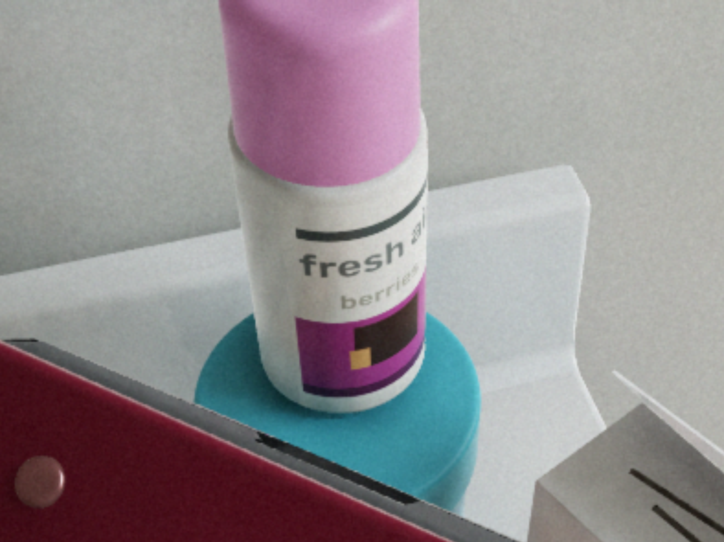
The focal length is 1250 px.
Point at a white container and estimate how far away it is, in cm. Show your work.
Location: (361, 241)
Edges: (246, 265), (426, 260)
Size in pixels = sqrt((426 - 246)^2 + (265 - 260)^2) = 180 px
Physical size: about 3.8 cm
Depth = focal length * physical size / size in pixels = 1250 * 3.8 / 180 = 26.4 cm
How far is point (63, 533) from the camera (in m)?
0.11
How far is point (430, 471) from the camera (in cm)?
28.9
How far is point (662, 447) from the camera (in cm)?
28.2
